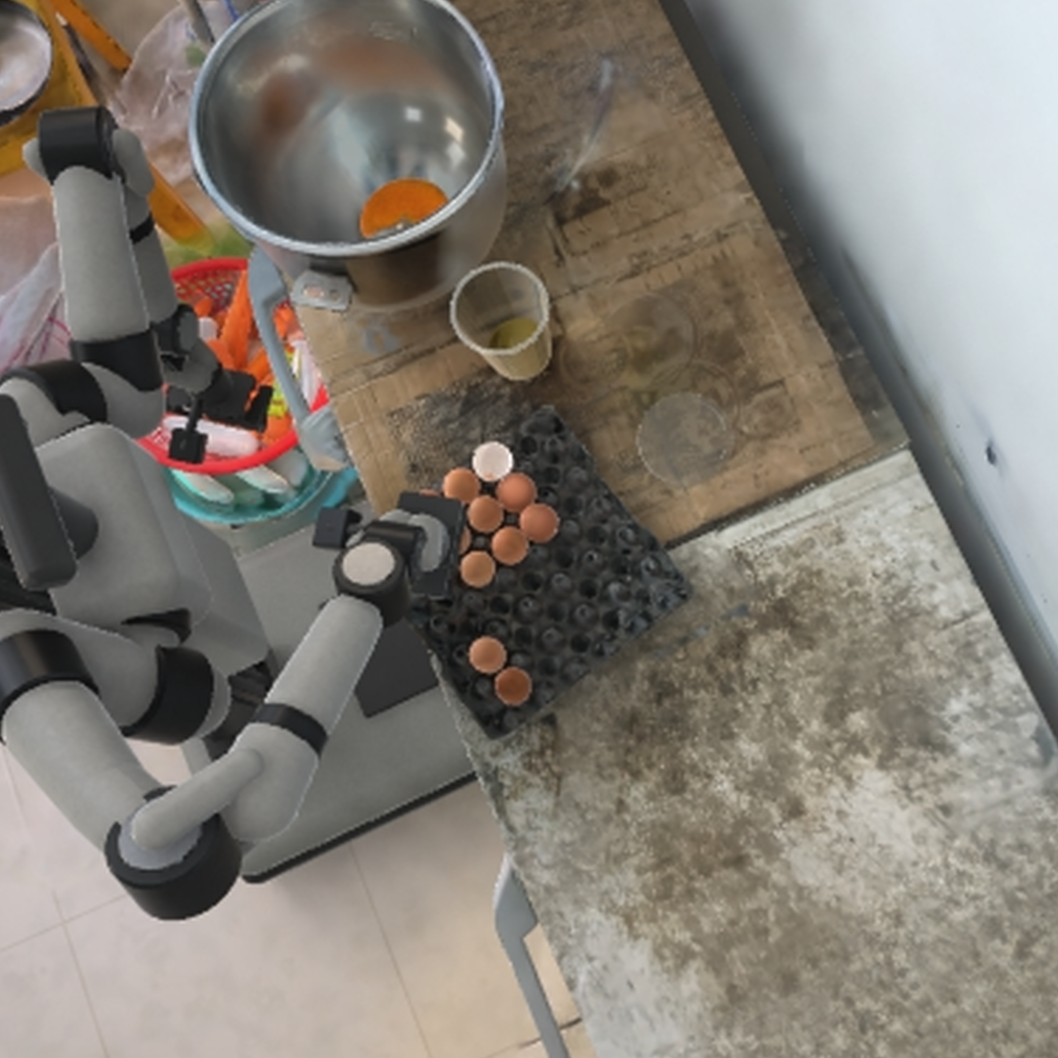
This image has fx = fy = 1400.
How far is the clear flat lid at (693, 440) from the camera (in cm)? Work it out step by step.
Real size ≈ 11.2 cm
Edge pixels: (638, 440), (733, 440)
Apparent size = 733 - 638 = 95 px
Distance = focal length * real size / apparent size = 1400 * 11.2 / 95 = 165.1 cm
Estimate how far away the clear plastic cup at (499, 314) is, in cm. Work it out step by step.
Real size ≈ 13.8 cm
Edge pixels: (496, 261), (504, 376)
Apparent size = sqrt((504 - 496)^2 + (376 - 261)^2) = 115 px
Distance = focal length * real size / apparent size = 1400 * 13.8 / 115 = 168.0 cm
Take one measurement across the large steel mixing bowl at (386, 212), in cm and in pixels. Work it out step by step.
Real size ≈ 32.2 cm
Edge pixels: (192, 143), (502, 143)
Apparent size = 502 - 192 = 310 px
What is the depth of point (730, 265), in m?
1.696
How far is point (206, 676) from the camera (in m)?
1.332
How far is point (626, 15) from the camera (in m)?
1.779
